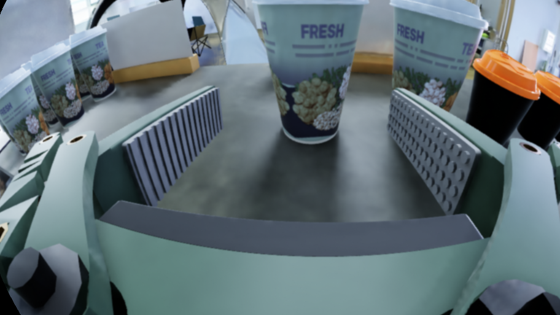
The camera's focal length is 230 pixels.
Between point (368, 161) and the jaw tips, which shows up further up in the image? The jaw tips are further up in the image.
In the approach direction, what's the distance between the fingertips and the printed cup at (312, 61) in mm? Counting only the direction the gripper points, the printed cup at (312, 61) is ahead of the jaw tips by 47 millimetres.
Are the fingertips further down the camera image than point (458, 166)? No.
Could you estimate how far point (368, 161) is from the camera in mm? From the viewpoint of this photo, point (368, 161) is 200 millimetres away.
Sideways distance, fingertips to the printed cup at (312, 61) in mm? The left-right offset of the printed cup at (312, 61) with respect to the end effector is 4 millimetres right.
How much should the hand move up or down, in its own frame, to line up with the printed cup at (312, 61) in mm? Looking through the wrist camera, the vertical separation between the gripper's forward line and the printed cup at (312, 61) is 18 millimetres up.
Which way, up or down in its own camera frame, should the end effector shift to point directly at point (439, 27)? The gripper, to aim squarely at point (439, 27), must move in the image up.
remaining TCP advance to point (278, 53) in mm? The fingertips would draw even with point (278, 53) after a forward move of 54 millimetres.
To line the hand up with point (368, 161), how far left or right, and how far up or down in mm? To center point (368, 161) on the tool axis, the gripper moves 55 millimetres right and 68 millimetres down.
